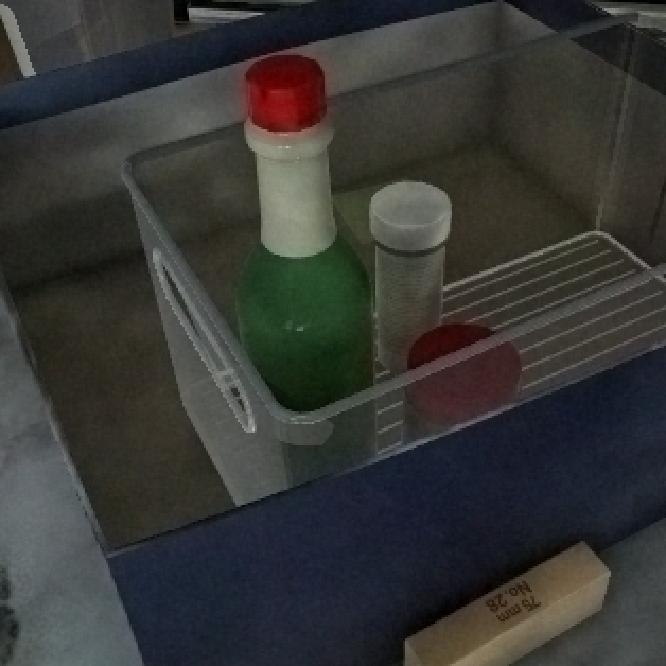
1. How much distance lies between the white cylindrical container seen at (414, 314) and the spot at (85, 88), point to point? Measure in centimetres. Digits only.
18.9
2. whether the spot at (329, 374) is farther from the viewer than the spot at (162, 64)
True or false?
False.
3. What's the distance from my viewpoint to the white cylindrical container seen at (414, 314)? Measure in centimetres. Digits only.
39.1
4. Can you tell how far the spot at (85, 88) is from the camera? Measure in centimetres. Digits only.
42.5
